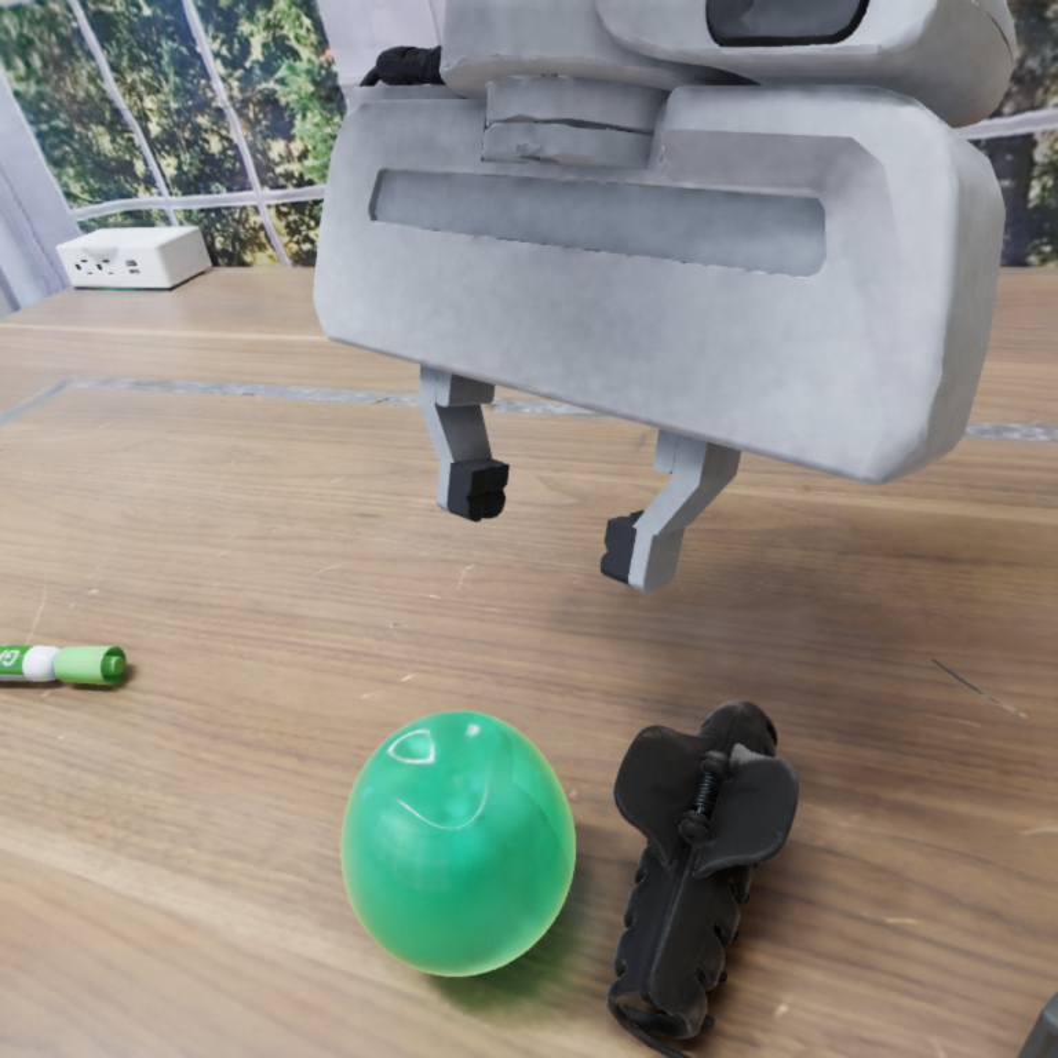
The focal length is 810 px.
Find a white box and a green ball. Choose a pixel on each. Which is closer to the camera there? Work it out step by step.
White box: at (98, 269), depth ≈ 86.0 cm
Green ball: at (430, 875), depth ≈ 20.1 cm
Depths: 20.1 < 86.0
Closer to the camera: green ball
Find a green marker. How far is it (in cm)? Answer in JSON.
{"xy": [32, 663], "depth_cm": 36.3}
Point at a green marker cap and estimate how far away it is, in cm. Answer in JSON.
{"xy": [99, 664], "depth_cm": 35.6}
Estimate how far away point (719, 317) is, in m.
0.181
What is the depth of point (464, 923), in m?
0.206
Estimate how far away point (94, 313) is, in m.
0.816
